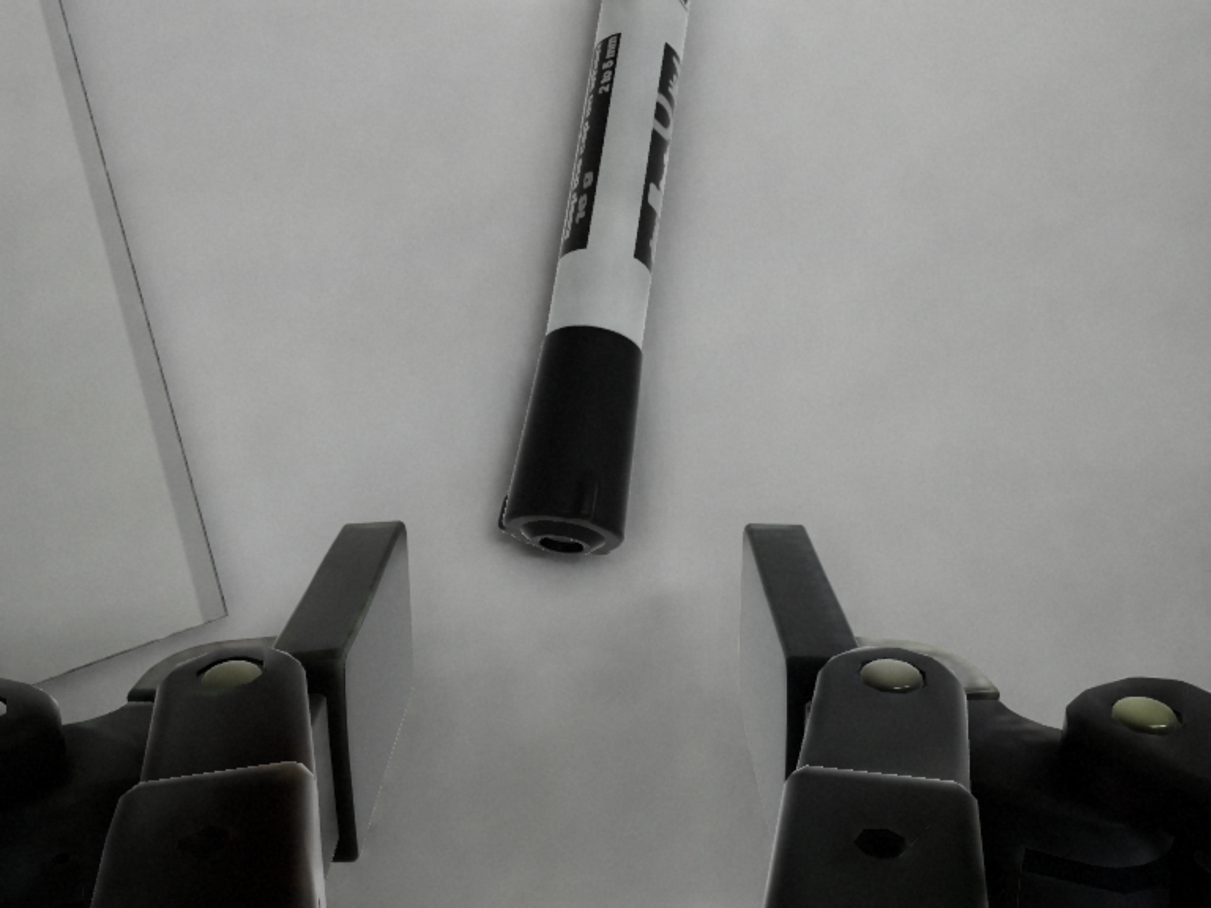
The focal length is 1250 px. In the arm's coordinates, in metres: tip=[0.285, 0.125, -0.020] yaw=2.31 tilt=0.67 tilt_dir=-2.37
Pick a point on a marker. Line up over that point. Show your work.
Marker: at (626, 178)
Where the gripper would land: (588, 675)
Offset right in the image ≈ 0.006 m
Offset up in the image ≈ 0.078 m
Image right, in the arm's axes = (cos(yaw), sin(yaw)) = (cos(2.31), sin(2.31)) = (-0.674, 0.739)
Image up, in the arm's axes = (-sin(yaw), cos(yaw)) = (-0.739, -0.674)
Move = offset right * image right + offset up * image up = 0.006 * (-0.674, 0.739) + 0.078 * (-0.739, -0.674) = (-0.062, -0.048) m
Goal = tip + move = (0.285, 0.125) + (-0.062, -0.048) = (0.223, 0.077) m
Length of the move = sqrt((-0.062)^2 + (-0.048)^2) = 0.078 m
Lined up to begin with (within 0.02 m)? 0.078 >= 0.02, so no
